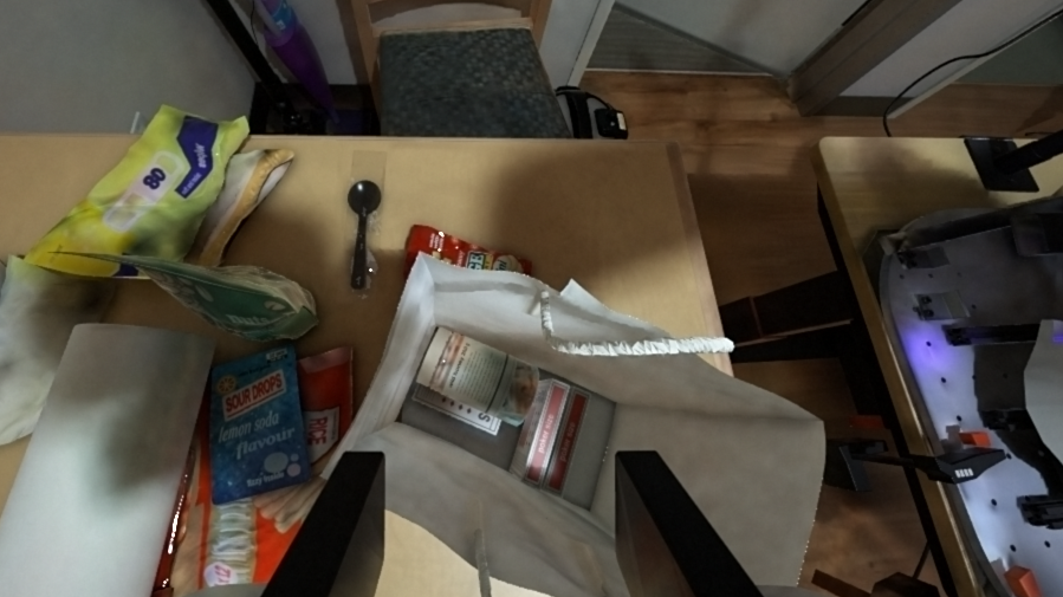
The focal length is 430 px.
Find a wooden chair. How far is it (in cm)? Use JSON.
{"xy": [501, 101], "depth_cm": 94.0}
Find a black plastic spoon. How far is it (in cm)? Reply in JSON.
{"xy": [358, 200], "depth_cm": 50.3}
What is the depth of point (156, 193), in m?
0.44
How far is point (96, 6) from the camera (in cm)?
72.8
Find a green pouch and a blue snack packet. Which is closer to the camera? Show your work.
Green pouch: pixel (254, 313), depth ≈ 33.4 cm
Blue snack packet: pixel (254, 389), depth ≈ 41.1 cm
Comparison: 33.4 < 41.1
Closer to the camera: green pouch
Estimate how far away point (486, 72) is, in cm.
96.4
